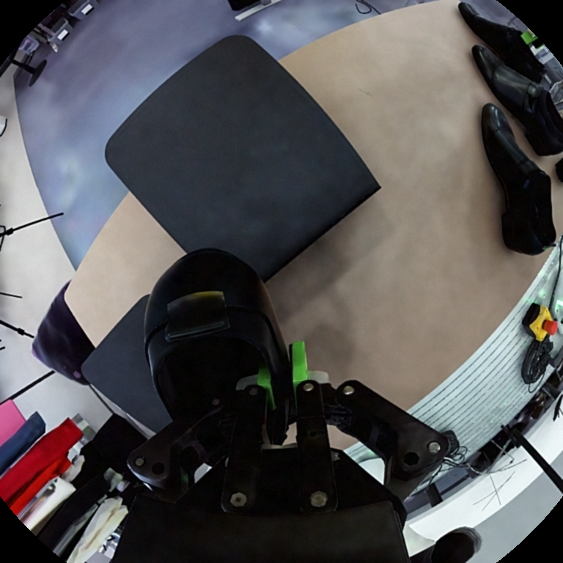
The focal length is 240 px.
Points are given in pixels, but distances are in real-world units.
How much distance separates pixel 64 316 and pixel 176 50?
174.6 cm

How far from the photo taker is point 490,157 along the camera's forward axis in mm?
266

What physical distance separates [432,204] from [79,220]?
1.91m

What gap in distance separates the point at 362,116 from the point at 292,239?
0.730 ft

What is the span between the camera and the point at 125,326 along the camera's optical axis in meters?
0.23

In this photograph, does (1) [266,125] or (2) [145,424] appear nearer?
(1) [266,125]

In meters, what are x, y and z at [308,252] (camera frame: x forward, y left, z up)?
(0.322, -0.036, 0.039)

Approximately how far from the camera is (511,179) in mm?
233

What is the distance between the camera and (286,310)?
337 mm

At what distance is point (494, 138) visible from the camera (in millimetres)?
237

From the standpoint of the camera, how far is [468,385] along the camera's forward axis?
0.48m

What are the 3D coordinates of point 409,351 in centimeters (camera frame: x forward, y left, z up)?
(33.5, -20.0, -11.0)

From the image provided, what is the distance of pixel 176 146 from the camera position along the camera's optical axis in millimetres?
209

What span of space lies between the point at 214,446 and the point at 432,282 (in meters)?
0.35

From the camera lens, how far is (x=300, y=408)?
0.10 meters

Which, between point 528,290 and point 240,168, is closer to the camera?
point 240,168

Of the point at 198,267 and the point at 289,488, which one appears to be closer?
the point at 289,488
